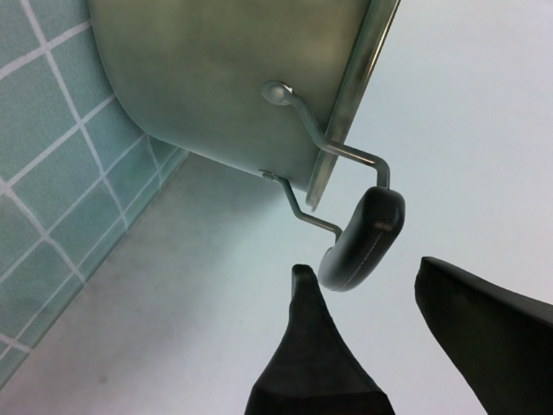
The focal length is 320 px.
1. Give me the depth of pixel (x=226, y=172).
It's roughly 30.8 cm from the lens.
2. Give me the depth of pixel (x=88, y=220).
It's roughly 18.5 cm from the lens.
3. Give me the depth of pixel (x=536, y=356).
It's roughly 7.8 cm from the lens.
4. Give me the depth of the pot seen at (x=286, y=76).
It's roughly 12.5 cm from the lens.
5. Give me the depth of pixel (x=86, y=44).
It's roughly 14.4 cm from the lens.
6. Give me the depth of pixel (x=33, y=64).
It's roughly 12.2 cm from the lens.
